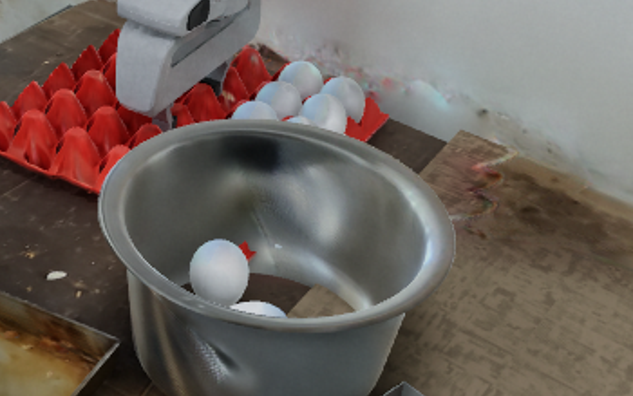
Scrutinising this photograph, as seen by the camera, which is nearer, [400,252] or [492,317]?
[400,252]

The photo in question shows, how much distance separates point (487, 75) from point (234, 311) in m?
0.510

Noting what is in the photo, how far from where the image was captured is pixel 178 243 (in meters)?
0.928

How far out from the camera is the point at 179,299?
0.734 m

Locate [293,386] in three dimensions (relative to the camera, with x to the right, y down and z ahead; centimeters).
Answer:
(-1.5, 12.4, 78.9)

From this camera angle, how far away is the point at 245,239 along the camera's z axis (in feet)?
3.147

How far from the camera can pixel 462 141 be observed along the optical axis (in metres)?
1.181

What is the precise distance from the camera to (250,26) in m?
1.119

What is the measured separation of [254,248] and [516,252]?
23.6 cm

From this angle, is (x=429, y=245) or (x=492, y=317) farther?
(x=492, y=317)

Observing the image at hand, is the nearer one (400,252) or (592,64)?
(400,252)

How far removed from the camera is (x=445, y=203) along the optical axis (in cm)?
108.7

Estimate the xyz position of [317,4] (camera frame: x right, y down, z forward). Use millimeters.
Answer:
(1, -197, 1214)

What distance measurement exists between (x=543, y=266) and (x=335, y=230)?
0.203 metres

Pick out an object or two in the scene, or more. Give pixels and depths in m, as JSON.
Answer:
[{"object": "large metal pot", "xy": [371, 241], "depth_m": 0.919}]

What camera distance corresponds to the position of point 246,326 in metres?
0.726

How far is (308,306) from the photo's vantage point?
93.9 cm

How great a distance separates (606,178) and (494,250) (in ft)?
0.572
